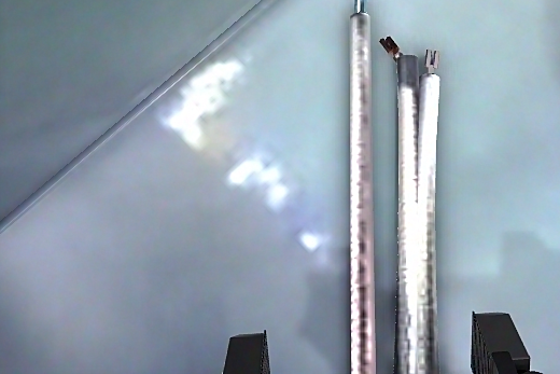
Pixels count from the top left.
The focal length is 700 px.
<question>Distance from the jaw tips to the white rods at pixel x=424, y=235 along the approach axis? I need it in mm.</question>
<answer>approximately 66 millimeters</answer>
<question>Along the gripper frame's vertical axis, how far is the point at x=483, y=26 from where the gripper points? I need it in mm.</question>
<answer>up 50 millimeters</answer>
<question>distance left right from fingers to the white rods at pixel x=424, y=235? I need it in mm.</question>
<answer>right 24 millimeters</answer>
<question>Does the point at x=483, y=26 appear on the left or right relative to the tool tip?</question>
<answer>right</answer>
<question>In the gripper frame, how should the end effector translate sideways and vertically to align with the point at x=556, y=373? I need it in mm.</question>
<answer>right 65 millimeters and down 47 millimeters</answer>
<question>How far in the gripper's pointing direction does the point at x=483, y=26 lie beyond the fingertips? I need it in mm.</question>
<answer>approximately 125 millimeters</answer>
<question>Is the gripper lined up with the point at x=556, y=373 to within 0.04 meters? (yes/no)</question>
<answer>no</answer>
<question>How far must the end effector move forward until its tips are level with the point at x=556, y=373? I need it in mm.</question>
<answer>approximately 41 millimeters</answer>
